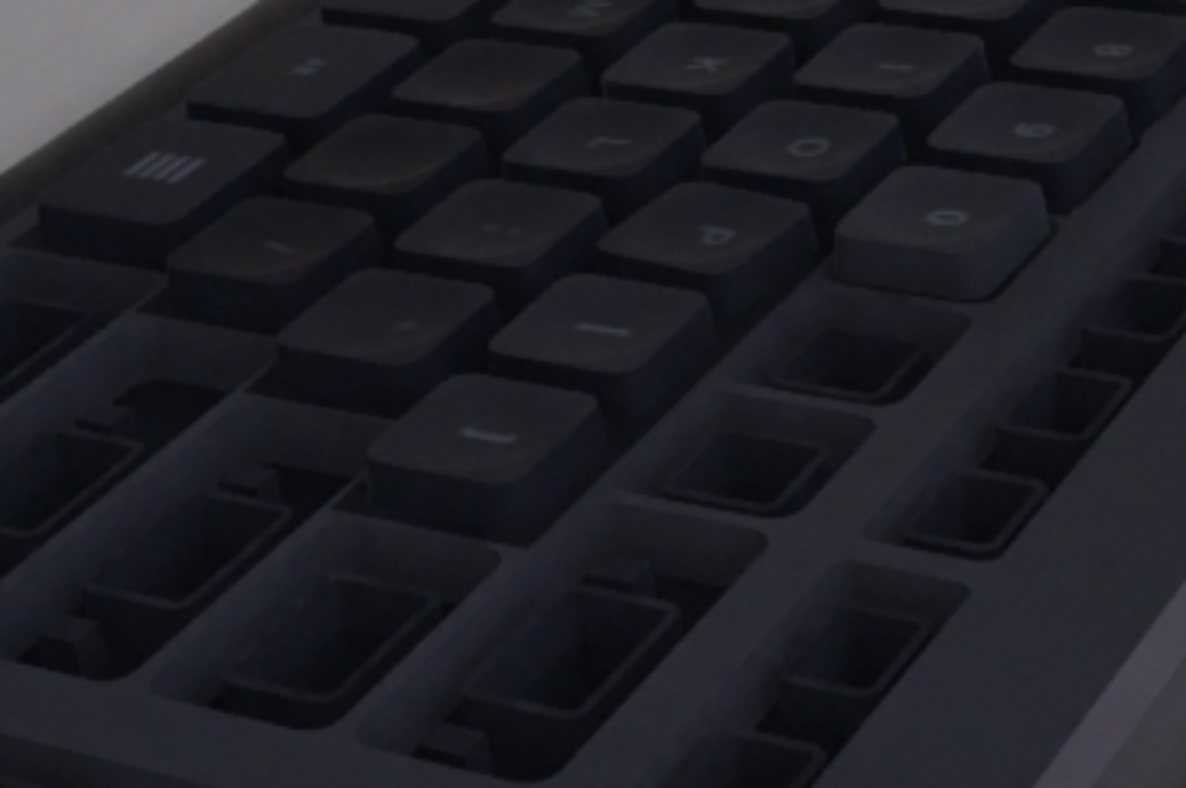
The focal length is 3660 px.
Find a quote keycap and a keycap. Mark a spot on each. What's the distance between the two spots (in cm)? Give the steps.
Quote keycap: at (333, 350), depth ~ 31.8 cm
Keycap: at (640, 333), depth ~ 31.6 cm
Difference in the image plane ~ 2.7 cm
Depth difference = 31.8 - 31.6 = 0.2 cm
Straight-line distance = sqrt(difference in the image plane**2 + depth difference**2) = sqrt(2.7**2 + 0.2**2) = 2.7 cm
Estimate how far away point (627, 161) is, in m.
0.348
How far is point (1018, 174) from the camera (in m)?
0.339
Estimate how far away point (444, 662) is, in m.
0.282
